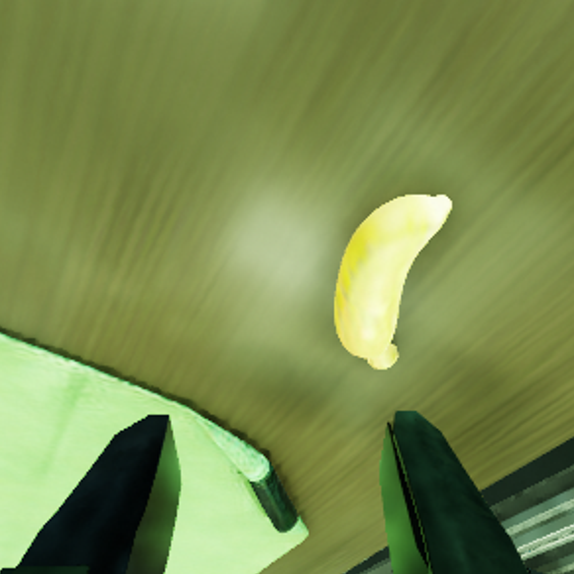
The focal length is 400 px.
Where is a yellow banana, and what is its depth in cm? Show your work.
Pixel: (360, 323)
Endpoints: (353, 353), (410, 194)
Size in pixels = √((410 − 353)² + (353 − 194)²) = 169 px
Physical size ≈ 5.2 cm
Depth = focal length × physical size / size in pixels = 400 × 5.2 / 169 = 12.3 cm
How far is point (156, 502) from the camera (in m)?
0.085
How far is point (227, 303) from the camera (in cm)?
14.1
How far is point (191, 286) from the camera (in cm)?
13.7
